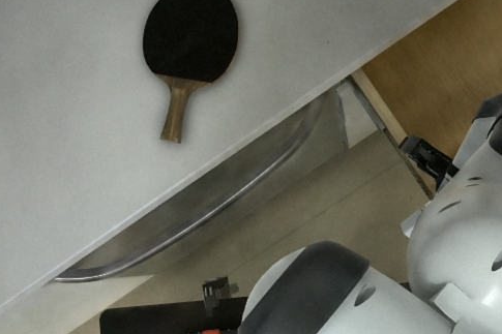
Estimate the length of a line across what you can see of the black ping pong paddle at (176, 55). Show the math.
Real span ~ 14.1 cm
Opposite edges: (143, 34), (216, 81)
Apparent span = sqrt((216 - 143)**2 + (81 - 34)**2) = 87 px
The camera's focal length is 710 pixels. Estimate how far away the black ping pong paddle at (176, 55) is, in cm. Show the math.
Depth = focal length * real span / apparent span = 710 * 14.1 / 87 = 115.1 cm
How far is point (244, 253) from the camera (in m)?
1.99
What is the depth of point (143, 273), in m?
1.74
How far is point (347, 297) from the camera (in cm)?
41.6
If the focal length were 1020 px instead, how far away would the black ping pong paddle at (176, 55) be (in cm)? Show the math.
Depth = focal length * real span / apparent span = 1020 * 14.1 / 87 = 165.3 cm
